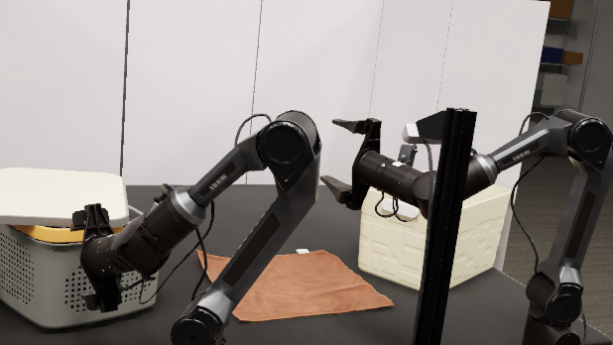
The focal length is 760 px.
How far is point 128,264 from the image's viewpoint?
101.5 centimetres

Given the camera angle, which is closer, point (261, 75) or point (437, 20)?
point (437, 20)

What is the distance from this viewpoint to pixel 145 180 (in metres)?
2.33

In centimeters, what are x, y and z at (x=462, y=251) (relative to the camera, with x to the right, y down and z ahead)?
(34.9, 17.6, 169.9)

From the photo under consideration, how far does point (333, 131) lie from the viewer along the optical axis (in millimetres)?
2520

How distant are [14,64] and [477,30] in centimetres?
125.8

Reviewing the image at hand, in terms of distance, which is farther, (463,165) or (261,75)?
(261,75)

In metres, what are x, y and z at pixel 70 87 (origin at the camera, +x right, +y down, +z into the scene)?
(-0.670, -0.241, 2.184)

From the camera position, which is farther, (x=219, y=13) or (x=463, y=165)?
(x=219, y=13)

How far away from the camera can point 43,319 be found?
1306 millimetres

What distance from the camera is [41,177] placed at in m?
1.50

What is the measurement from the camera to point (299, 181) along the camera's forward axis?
36.98 inches

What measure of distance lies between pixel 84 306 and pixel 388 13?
1484 mm

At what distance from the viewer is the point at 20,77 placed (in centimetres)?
212.8

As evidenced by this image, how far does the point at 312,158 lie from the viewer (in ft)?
3.03

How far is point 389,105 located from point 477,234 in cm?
78.3

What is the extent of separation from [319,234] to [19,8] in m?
1.02
